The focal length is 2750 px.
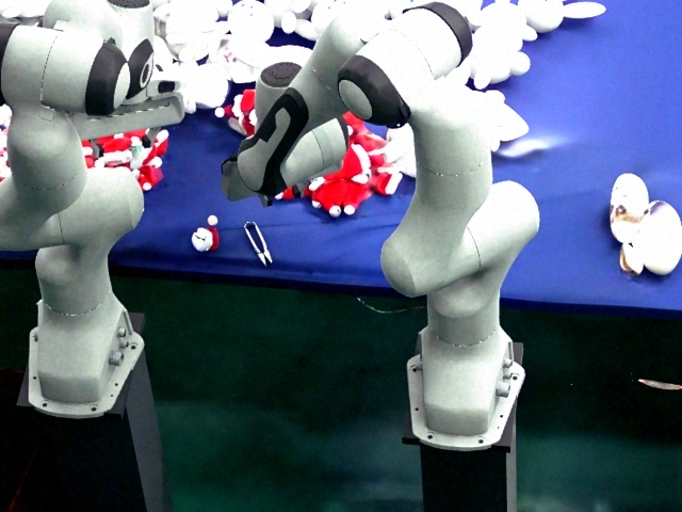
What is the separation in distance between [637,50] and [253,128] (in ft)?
2.272

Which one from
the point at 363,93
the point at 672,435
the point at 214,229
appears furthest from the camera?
the point at 672,435

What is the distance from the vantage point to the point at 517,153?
4.671 m

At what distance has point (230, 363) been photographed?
5292mm

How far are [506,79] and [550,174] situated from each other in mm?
230

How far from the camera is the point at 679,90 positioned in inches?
186.62

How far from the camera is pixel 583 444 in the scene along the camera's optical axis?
5.127 meters

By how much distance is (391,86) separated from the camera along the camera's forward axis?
3856mm

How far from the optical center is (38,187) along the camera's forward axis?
3991 millimetres

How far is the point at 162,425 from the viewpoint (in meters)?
5.209

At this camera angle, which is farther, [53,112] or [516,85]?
[516,85]

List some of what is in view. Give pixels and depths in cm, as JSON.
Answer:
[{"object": "little hat", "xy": [120, 147], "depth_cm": 463.0}, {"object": "white plush toy", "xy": [179, 27], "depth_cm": 479.5}]

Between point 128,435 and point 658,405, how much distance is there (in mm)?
1146

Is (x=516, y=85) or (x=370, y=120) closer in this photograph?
(x=370, y=120)

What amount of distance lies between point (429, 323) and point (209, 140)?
67.3cm

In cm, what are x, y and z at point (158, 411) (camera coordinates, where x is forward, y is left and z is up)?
(523.0, 34.8, -29.5)

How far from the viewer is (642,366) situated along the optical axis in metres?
5.232

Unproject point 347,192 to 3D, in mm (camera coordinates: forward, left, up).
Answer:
(4610, -12, 106)
